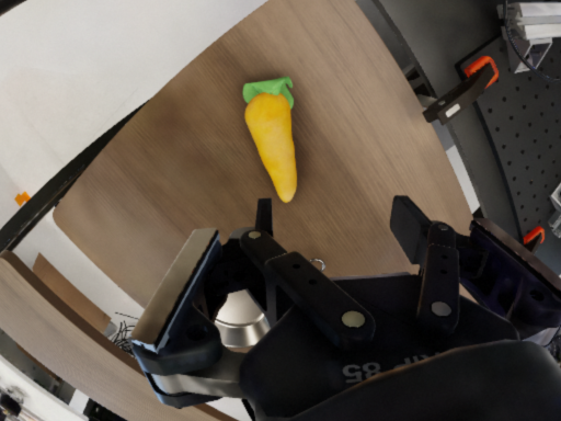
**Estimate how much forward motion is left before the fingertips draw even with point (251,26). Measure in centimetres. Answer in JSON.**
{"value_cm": 15.9}

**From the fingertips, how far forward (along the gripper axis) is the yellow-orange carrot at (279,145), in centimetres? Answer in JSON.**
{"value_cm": 12.4}

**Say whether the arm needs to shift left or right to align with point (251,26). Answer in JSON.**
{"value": "left"}

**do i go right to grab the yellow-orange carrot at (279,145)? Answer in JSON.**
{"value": false}

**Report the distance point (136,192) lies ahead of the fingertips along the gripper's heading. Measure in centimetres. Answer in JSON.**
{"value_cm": 15.9}

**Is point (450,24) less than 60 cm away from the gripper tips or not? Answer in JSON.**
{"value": true}

